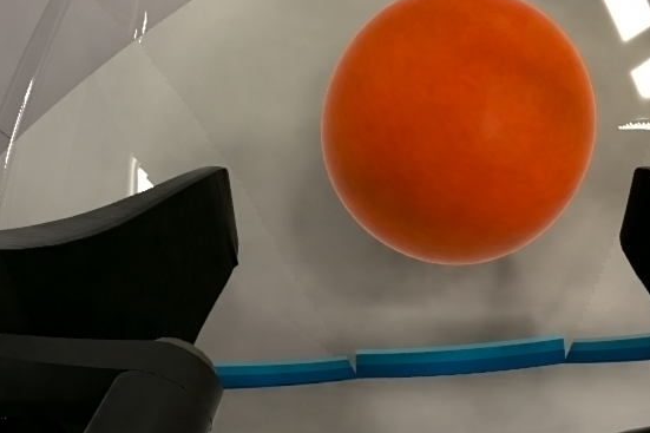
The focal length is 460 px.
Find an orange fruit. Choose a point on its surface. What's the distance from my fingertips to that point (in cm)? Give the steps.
Where the fingertips would meet: at (436, 213), depth ≈ 10.5 cm
Orange fruit: at (421, 138), depth ≈ 9.4 cm
Ahead = object depth - fingertip depth = 9.4 - 10.5 = -1.1 cm
Right of the fingertips ≈ -0.4 cm
Down from the fingertips ≈ -1.7 cm
Distance = √(ahead² + right² + down²) = √((-1.1)² + (-0.4)² + (-1.7)²) = 2.1 cm
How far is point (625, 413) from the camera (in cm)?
12.5
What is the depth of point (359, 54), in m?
0.106
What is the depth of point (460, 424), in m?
0.138
